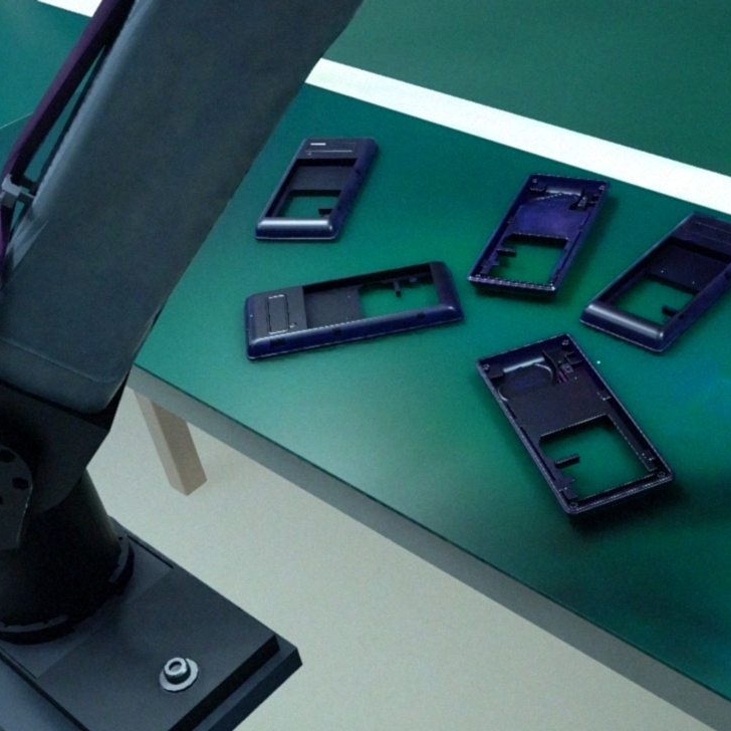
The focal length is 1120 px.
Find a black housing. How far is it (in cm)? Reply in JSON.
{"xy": [340, 314], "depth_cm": 65.2}
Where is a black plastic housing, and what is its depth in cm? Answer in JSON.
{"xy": [571, 397], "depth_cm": 57.4}
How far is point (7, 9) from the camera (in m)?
1.100
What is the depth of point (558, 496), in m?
0.517
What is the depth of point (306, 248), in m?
0.719
